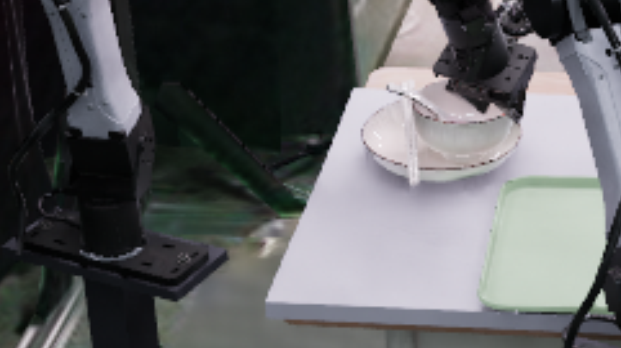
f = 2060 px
Operator: Need depth of point <609, 94> from the camera. A rough figure will do. Tell me briefly.
Robot: Point <609, 94> sits 6 feet from the camera.
Operator: From the camera, how far is point <519, 21>? A rough figure will do. Tell me briefly.
Robot: Measured from the camera, point <519, 21> is 7 feet away.
Operator: Find the depth of point <434, 197>. A rough figure will do. Tell me briefly.
Robot: From where the picture was taken, point <434, 197> is about 7 feet away.
